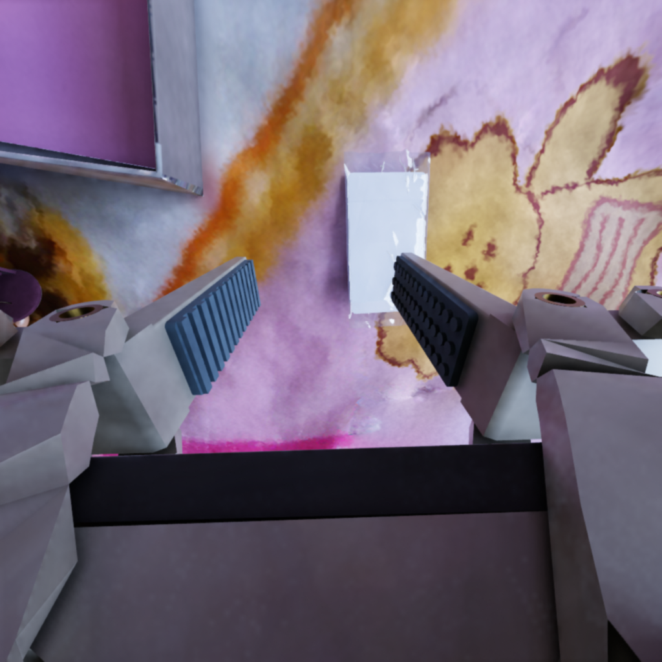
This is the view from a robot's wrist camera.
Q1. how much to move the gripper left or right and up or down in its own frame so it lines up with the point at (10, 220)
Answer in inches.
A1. 6.0 in left; 0.8 in up.

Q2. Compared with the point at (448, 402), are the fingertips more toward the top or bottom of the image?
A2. Top.

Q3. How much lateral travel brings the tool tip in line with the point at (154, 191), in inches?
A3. 3.3 in left.

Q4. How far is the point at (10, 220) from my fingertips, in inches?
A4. 6.1 in.

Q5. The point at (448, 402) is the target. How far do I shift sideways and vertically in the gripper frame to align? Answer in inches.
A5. 4.0 in right; 4.7 in down.

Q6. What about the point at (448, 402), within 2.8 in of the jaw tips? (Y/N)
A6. N.

